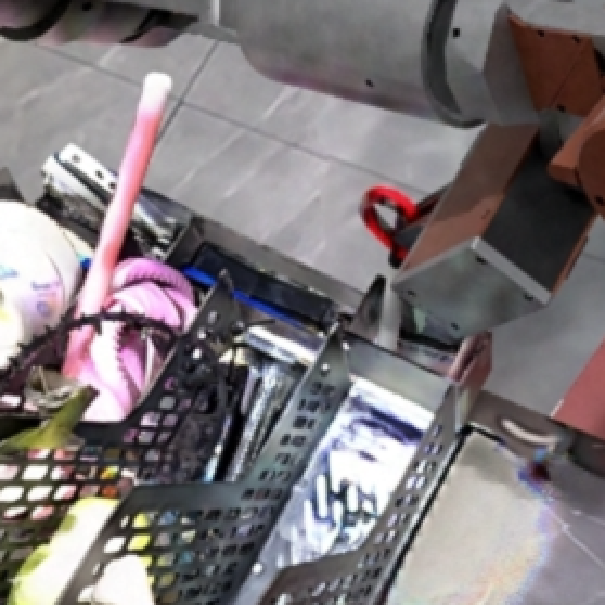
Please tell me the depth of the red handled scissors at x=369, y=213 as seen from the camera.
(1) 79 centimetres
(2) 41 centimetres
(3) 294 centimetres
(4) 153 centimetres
(1)
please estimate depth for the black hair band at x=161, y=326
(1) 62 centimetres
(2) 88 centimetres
(2)
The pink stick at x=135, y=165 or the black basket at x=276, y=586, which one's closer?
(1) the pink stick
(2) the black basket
(2)
